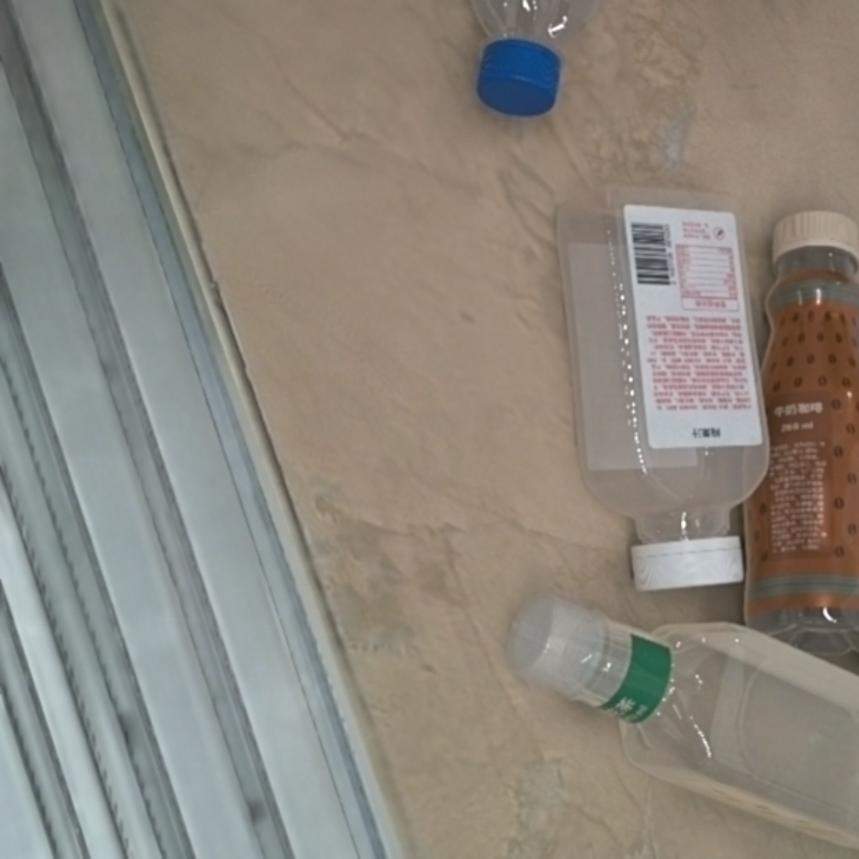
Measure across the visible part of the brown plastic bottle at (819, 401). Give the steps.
Physical size ≈ 16.7 cm
Opposite edges: (818, 238), (823, 653)
Size in the image = √((823 − 818)² + (653 − 238)²) = 415 px
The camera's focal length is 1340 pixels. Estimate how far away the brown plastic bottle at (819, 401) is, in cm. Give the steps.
Depth = focal length × physical size ÷ size in the image = 1340 × 16.7 ÷ 415 = 53.9 cm
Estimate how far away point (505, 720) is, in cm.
47.4
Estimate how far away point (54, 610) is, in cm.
41.9
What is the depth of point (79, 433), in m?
0.434
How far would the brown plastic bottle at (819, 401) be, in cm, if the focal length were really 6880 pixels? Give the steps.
Depth = focal length × physical size ÷ size in the image = 6880 × 16.7 ÷ 415 = 276.9 cm
